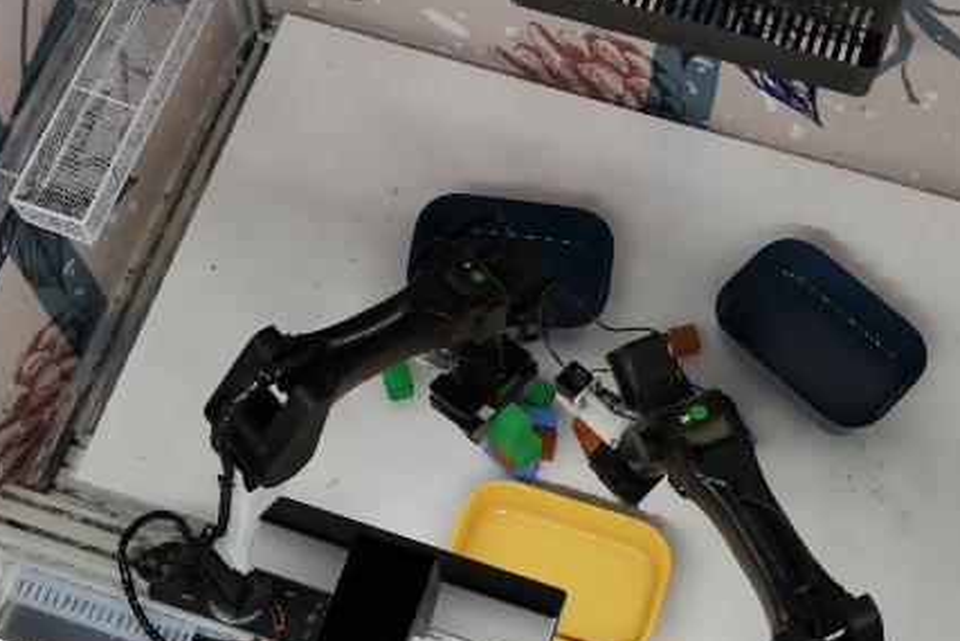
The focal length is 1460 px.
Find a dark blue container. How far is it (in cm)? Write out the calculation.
Position in the image: (814, 300)
Edges: (739, 268), (896, 403)
Size in pixels = sqrt((896 - 739)**2 + (403 - 268)**2) = 207 px
Physical size ~ 25.0 cm
Distance from the camera = focal length * physical size / size in pixels = 1460 * 25.0 / 207 = 176.3 cm
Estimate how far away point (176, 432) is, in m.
1.747
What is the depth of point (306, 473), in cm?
173.0
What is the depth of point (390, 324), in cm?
133.9
